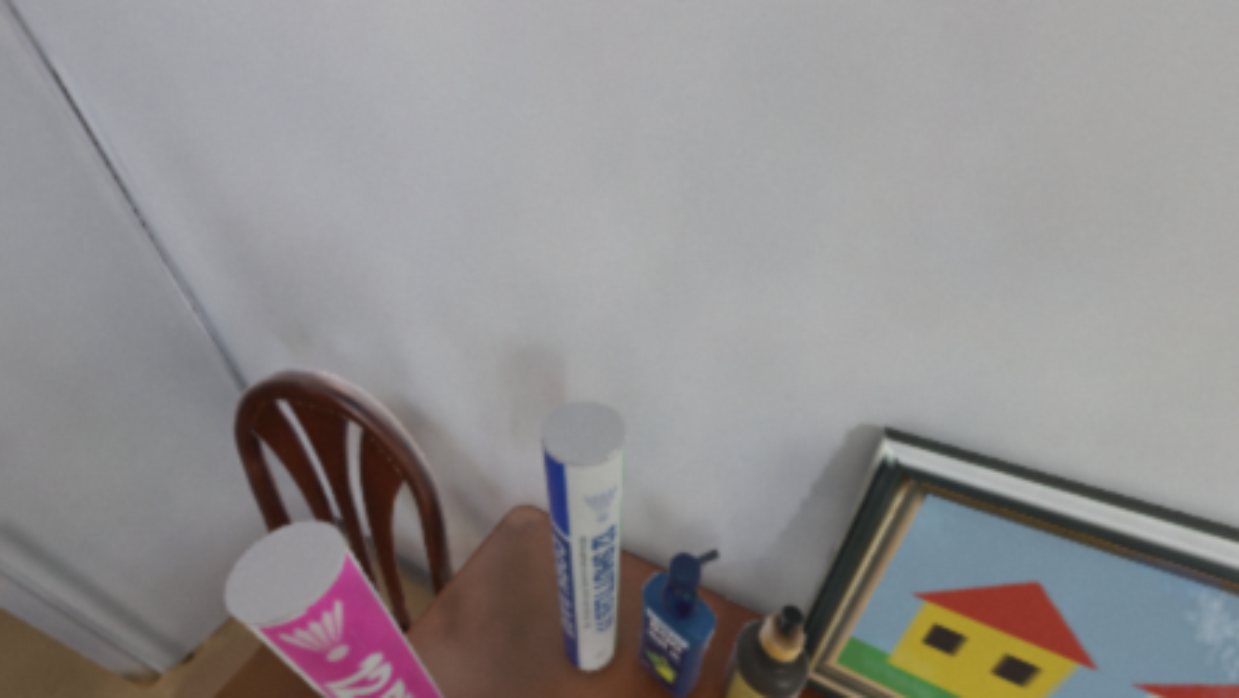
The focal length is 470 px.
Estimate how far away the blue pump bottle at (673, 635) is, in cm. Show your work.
Actual span ≈ 7.3 cm
Endpoints: (642, 625), (708, 647)
Apparent span = √((708 − 642)² + (647 − 625)²) = 70 px
Depth = focal length × actual span ÷ apparent span = 470 × 7.3 ÷ 70 = 49.0 cm
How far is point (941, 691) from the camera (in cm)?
49.1
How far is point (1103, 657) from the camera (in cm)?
39.7
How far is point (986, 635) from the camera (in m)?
0.441
